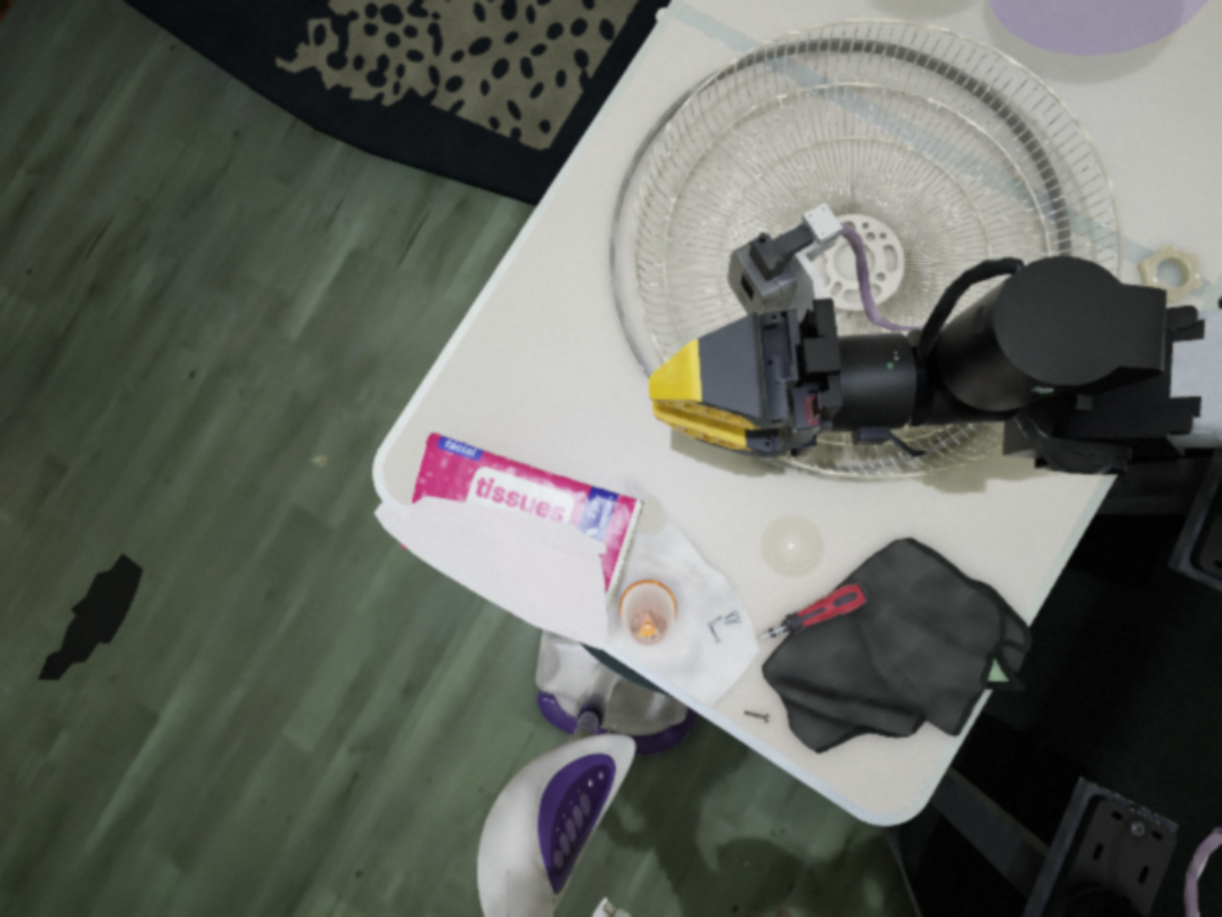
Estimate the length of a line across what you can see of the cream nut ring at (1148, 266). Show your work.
Real size ≈ 4.9 cm
Opposite edges: (1155, 251), (1186, 294)
Size in pixels = √((1186 − 1155)² + (294 − 251)²) = 53 px
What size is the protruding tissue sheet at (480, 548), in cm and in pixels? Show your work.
Real size ≈ 20.1 cm
Opposite edges: (375, 510), (604, 593)
Size in pixels = √((604 − 375)² + (593 − 510)²) = 244 px
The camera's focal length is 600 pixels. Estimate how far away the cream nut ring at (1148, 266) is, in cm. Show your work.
Depth = focal length × real size ÷ size in pixels = 600 × 4.9 ÷ 53 = 55.5 cm
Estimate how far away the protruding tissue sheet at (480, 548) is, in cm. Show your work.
Depth = focal length × real size ÷ size in pixels = 600 × 20.1 ÷ 244 = 49.4 cm
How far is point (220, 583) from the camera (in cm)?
116.3
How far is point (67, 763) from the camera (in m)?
1.147
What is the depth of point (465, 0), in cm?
121.6
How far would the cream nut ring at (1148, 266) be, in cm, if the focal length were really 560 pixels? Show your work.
Depth = focal length × real size ÷ size in pixels = 560 × 4.9 ÷ 53 = 51.8 cm
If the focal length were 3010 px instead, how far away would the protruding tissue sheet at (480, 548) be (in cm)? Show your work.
Depth = focal length × real size ÷ size in pixels = 3010 × 20.1 ÷ 244 = 248.0 cm
